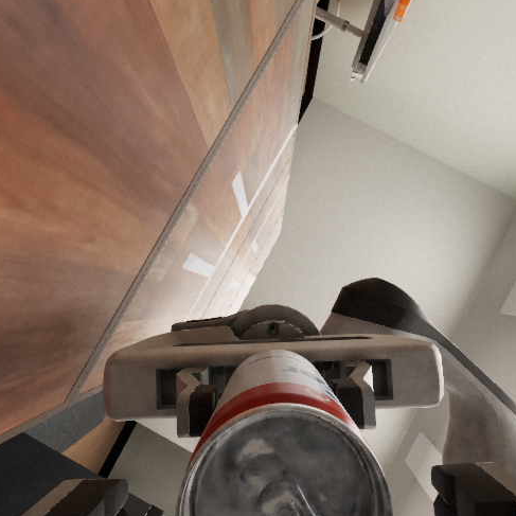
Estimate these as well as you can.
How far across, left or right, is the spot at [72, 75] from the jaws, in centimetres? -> left 10.2 cm
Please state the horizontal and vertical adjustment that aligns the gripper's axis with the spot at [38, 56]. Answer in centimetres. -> left 10.5 cm, then up 15.8 cm
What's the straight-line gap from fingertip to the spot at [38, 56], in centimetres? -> around 19.3 cm
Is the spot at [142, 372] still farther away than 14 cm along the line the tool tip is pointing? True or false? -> false
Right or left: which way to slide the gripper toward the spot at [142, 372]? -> left
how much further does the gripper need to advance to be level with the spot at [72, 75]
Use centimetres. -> around 5.4 cm
